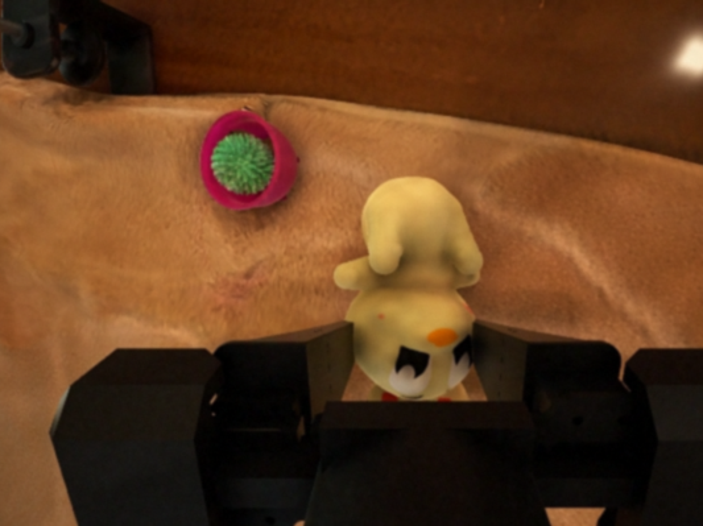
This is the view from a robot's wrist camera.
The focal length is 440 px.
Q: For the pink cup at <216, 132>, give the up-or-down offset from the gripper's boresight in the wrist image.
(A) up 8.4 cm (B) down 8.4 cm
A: A
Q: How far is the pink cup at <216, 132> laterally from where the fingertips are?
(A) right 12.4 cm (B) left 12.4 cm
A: B
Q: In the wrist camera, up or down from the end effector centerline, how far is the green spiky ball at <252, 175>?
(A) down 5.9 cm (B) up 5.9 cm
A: B
